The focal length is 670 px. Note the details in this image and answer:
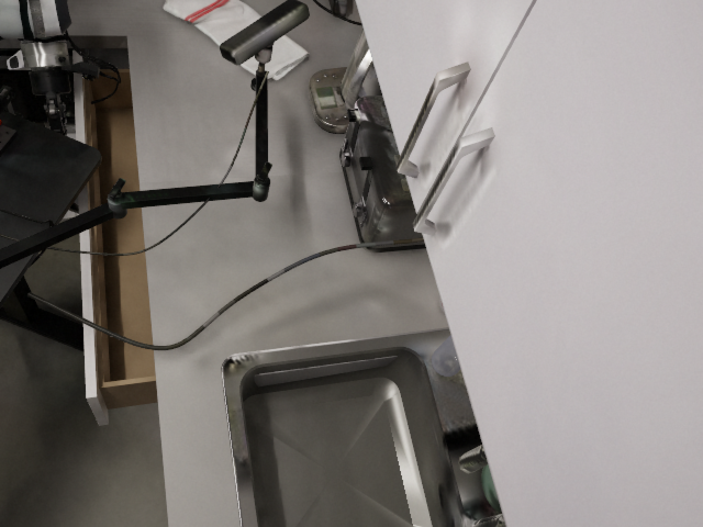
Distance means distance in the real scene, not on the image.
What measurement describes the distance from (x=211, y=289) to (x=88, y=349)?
0.243 m

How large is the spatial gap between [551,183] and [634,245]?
0.353 feet

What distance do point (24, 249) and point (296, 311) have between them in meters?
0.483

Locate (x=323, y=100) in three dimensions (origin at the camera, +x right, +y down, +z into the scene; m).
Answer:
(-0.063, -0.367, 1.518)

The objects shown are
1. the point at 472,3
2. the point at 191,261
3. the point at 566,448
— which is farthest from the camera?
the point at 191,261

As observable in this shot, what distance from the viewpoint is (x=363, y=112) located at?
1.329 metres

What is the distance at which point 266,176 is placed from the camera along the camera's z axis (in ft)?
3.701

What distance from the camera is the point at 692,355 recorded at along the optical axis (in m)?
0.420

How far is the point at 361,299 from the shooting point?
1.335 m

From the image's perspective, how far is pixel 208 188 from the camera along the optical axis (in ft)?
3.763

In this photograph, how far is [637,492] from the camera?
1.583 ft

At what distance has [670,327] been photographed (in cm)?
43.6

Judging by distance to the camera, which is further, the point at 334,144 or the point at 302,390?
the point at 334,144

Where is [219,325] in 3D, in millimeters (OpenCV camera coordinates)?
(-245, 115, 1249)

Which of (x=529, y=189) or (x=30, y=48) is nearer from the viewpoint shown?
(x=529, y=189)

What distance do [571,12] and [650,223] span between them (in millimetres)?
176

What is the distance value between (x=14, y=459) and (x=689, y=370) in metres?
1.958

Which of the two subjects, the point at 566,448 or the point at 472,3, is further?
the point at 472,3

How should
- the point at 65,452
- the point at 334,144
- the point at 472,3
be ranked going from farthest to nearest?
the point at 65,452, the point at 334,144, the point at 472,3

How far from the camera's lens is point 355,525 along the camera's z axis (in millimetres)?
1307

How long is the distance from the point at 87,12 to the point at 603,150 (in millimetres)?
1396

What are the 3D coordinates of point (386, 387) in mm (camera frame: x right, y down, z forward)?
(74, 263, 1438)

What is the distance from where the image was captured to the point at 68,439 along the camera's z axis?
77.57 inches
